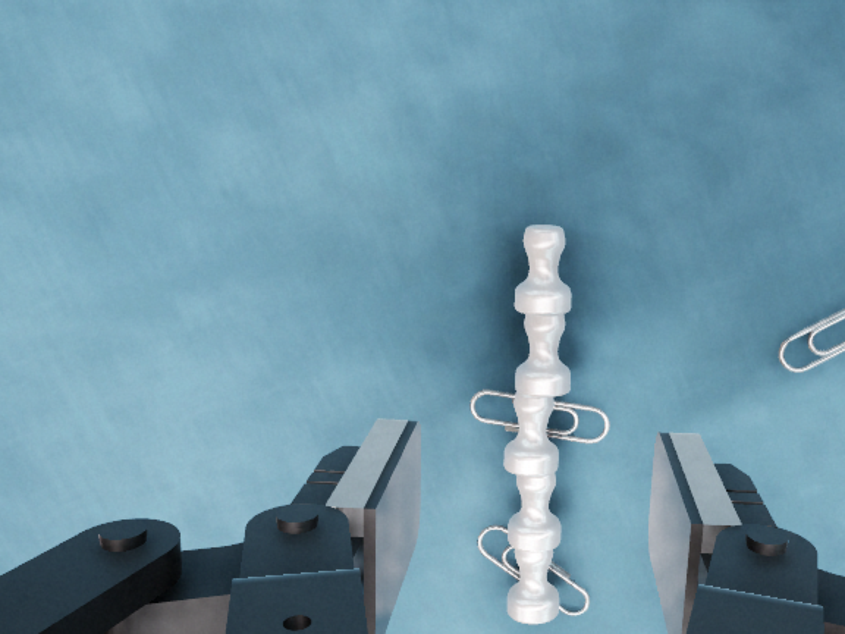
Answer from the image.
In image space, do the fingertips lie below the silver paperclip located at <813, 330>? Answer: yes
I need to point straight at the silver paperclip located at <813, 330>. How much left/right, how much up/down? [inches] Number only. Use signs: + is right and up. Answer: 2.1, 0.7
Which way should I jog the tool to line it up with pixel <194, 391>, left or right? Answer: left
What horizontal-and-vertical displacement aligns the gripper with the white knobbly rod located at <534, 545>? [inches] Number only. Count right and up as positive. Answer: 0.0, -0.9
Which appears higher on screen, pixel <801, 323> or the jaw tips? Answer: pixel <801, 323>
